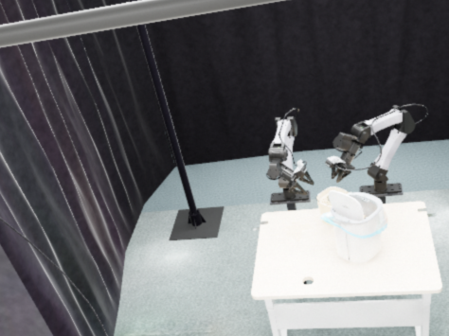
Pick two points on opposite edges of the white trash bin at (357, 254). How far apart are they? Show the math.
Physical size ≈ 19.8 cm
Edge pixels: (336, 243), (379, 250)
Apparent size = √((379 − 336)² + (250 − 243)²) = 44 px
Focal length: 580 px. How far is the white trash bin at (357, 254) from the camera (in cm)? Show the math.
Depth = focal length × physical size ÷ apparent size = 580 × 19.8 ÷ 44 = 261.0 cm
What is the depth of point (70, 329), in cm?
273.8
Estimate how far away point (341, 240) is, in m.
2.521
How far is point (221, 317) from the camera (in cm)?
337.5
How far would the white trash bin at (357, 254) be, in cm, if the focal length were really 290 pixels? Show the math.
Depth = focal length × physical size ÷ apparent size = 290 × 19.8 ÷ 44 = 130.5 cm
